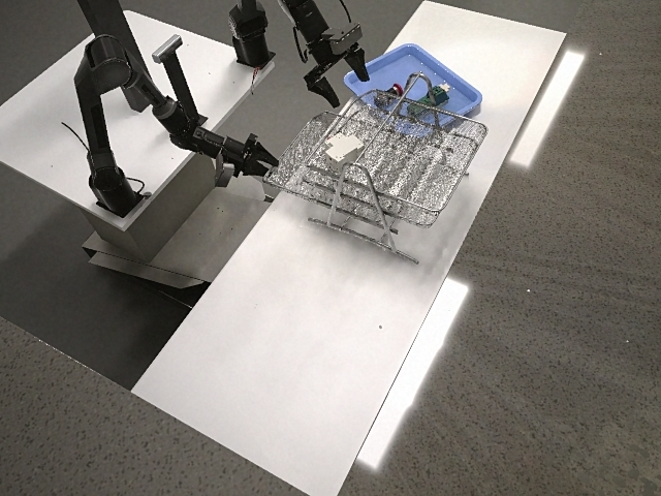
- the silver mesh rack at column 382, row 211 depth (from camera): 117.0 cm
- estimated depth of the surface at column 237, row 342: 119.2 cm
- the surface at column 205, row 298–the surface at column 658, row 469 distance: 90.5 cm
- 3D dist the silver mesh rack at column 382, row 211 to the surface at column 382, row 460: 48.4 cm
